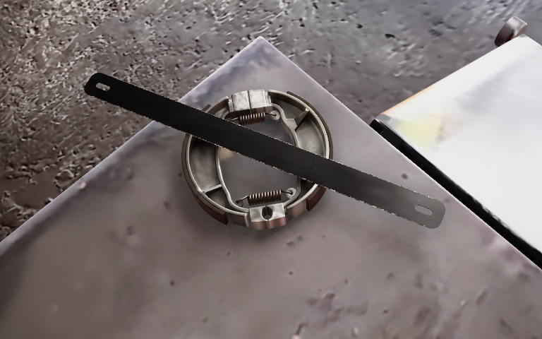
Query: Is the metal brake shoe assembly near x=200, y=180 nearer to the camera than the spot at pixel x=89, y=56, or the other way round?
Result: Between the metal brake shoe assembly near x=200, y=180 and the spot at pixel x=89, y=56, the nearer to the camera turns out to be the metal brake shoe assembly near x=200, y=180.
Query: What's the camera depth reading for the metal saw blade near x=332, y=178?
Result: From the viewpoint of this photo, the metal saw blade near x=332, y=178 is 0.475 m away.
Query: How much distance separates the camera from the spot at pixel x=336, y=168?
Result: Measured from the camera, the spot at pixel x=336, y=168 is 0.479 m away.
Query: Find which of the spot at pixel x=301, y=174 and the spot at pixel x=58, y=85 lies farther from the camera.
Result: Comparing the spot at pixel x=58, y=85 and the spot at pixel x=301, y=174, the more distant object is the spot at pixel x=58, y=85.
